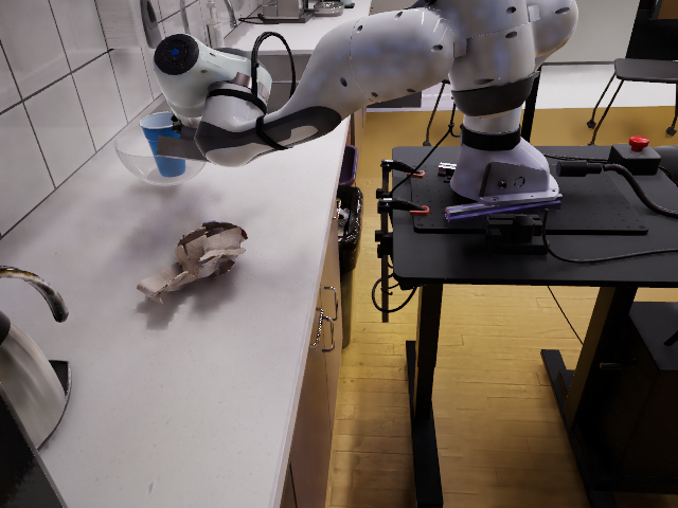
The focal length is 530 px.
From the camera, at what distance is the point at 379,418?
1702 millimetres

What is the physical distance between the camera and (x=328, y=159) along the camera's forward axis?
1.280 m

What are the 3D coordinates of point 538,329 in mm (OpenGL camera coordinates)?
(754, -286, -2012)

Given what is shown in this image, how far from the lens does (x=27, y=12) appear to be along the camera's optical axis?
1.090 m

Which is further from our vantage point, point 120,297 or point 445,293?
point 445,293

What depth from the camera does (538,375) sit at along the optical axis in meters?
1.826

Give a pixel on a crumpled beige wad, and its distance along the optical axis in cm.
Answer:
(225, 239), 85.1 cm

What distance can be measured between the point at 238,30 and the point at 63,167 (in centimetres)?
159.7

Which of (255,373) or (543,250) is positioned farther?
(543,250)

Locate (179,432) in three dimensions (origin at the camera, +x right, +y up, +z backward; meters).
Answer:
(-0.192, -0.215, -0.642)

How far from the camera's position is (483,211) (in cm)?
108.6

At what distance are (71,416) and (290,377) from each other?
10.90 inches

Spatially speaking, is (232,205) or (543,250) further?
(232,205)

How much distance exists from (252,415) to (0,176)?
0.741m

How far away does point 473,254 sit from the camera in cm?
101.3

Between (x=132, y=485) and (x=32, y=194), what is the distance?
773 millimetres

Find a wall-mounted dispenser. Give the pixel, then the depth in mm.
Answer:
[152,19], 1418 mm

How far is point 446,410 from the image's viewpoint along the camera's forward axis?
1720 mm

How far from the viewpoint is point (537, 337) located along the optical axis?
198.0 centimetres
